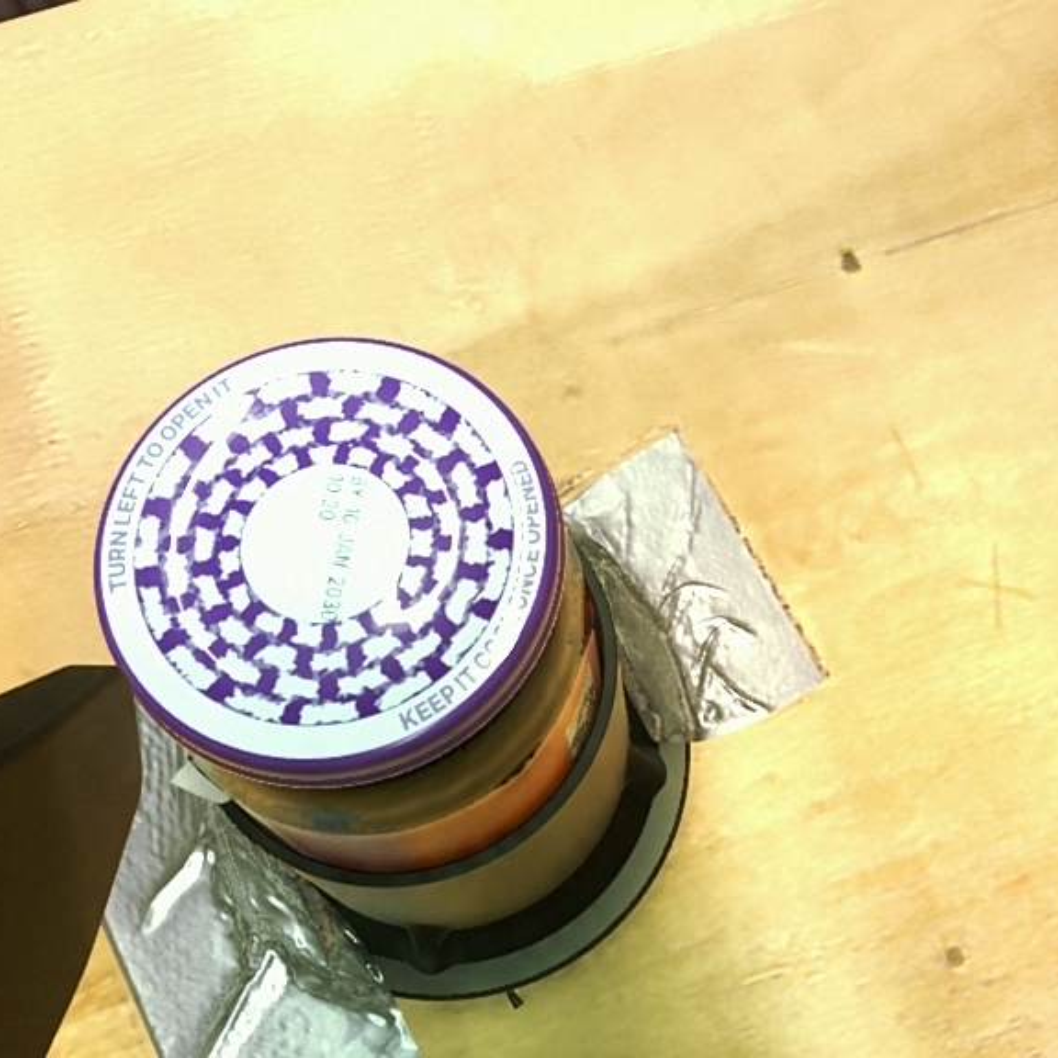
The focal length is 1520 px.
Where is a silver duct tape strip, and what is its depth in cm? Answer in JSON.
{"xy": [680, 544], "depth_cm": 35.5}
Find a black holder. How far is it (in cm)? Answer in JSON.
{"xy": [629, 816], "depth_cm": 32.5}
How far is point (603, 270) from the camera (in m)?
0.382
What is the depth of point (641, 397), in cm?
36.9
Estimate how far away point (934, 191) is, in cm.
38.9
